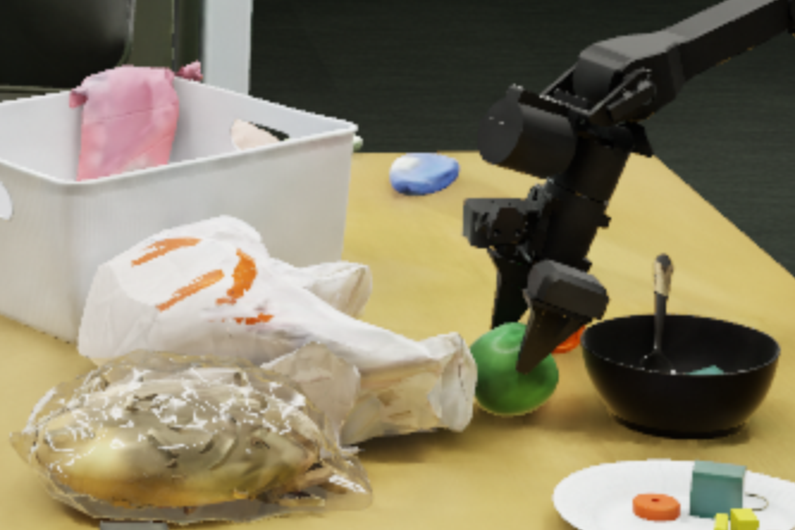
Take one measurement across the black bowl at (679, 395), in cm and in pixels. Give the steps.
Real size ≈ 15.6 cm
Opposite edges: (584, 368), (770, 385)
Size in the image = √((770 − 584)² + (385 − 368)²) = 187 px
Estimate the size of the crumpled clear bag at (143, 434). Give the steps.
Real size ≈ 25.0 cm
Opposite edges: (26, 426), (341, 450)
Size in the image = √((341 − 26)² + (450 − 426)²) = 316 px
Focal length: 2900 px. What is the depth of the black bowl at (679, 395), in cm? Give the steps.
Depth = focal length × real size ÷ size in the image = 2900 × 15.6 ÷ 187 = 241.9 cm
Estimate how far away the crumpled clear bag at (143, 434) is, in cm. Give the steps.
Depth = focal length × real size ÷ size in the image = 2900 × 25.0 ÷ 316 = 229.4 cm
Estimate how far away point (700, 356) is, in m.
2.559
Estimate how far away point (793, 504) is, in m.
2.280
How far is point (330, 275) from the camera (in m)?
2.662
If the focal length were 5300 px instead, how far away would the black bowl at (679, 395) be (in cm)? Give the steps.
Depth = focal length × real size ÷ size in the image = 5300 × 15.6 ÷ 187 = 442.1 cm
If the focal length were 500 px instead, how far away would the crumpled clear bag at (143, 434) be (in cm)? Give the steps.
Depth = focal length × real size ÷ size in the image = 500 × 25.0 ÷ 316 = 39.6 cm
